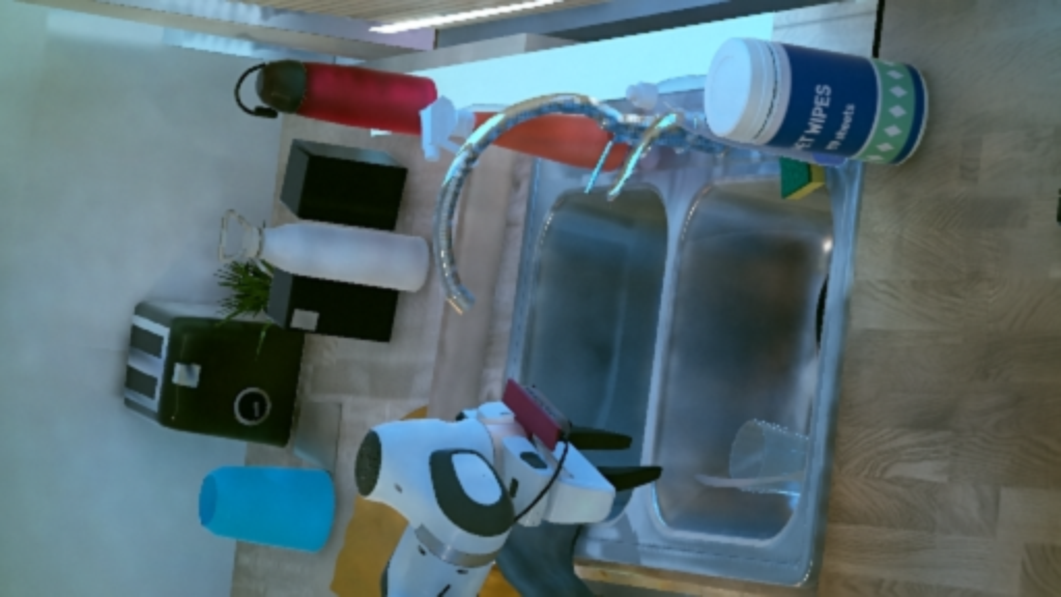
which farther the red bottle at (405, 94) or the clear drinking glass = The red bottle.
